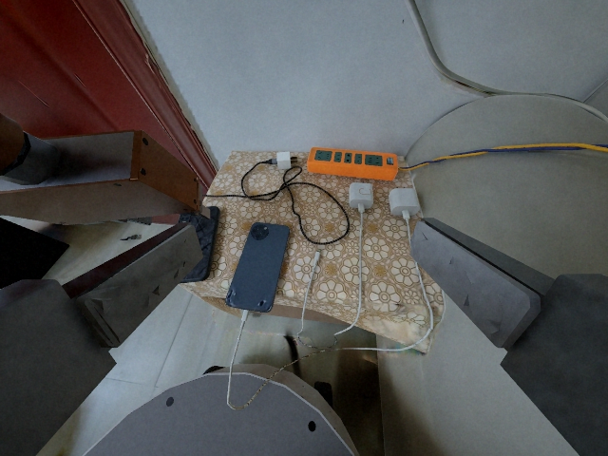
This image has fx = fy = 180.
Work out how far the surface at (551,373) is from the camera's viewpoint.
0.033 m.
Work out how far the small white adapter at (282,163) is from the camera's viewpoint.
0.406 m.
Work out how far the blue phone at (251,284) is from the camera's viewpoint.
0.280 m.
